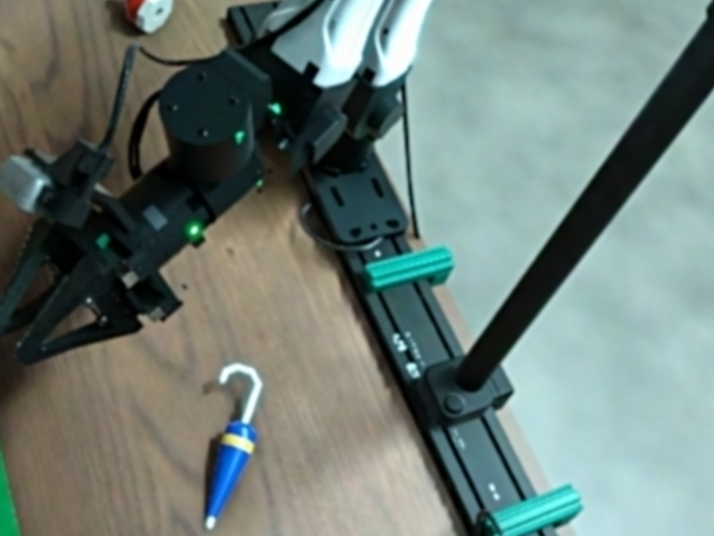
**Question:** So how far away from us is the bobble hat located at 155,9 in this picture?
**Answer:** Roughly 103.2 centimetres from the viewpoint.

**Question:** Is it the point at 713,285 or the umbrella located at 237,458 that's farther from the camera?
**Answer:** The point at 713,285 is the farther one.

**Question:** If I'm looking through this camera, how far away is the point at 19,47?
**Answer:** The point at 19,47 sits about 100.9 centimetres away.

